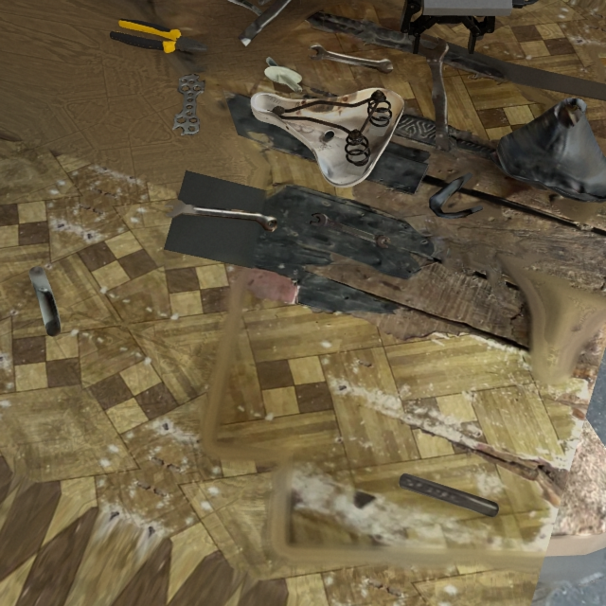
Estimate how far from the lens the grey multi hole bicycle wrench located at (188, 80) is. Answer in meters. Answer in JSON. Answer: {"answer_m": 1.61}
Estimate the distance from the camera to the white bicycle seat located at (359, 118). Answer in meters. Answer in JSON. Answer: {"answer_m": 1.54}
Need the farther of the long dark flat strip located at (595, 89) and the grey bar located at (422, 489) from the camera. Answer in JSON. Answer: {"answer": "long dark flat strip"}
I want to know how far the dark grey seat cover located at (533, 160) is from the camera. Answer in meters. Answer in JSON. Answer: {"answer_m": 1.48}
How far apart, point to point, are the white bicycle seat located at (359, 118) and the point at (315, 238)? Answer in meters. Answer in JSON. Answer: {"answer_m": 0.26}
